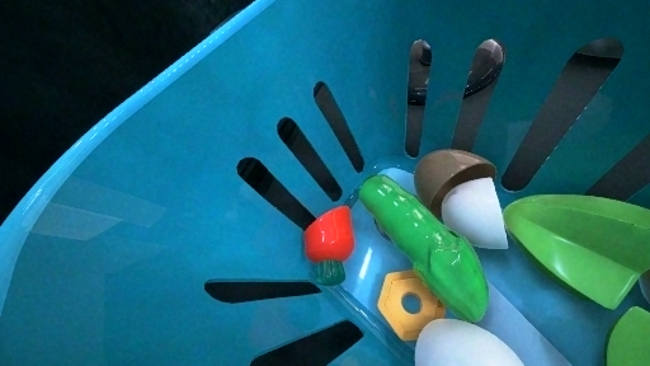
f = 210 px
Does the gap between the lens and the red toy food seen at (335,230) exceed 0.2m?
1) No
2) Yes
1
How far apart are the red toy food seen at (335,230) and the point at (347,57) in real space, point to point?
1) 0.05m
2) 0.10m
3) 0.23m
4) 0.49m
2
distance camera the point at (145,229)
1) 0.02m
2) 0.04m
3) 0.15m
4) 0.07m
4
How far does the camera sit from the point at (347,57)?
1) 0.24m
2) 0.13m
2
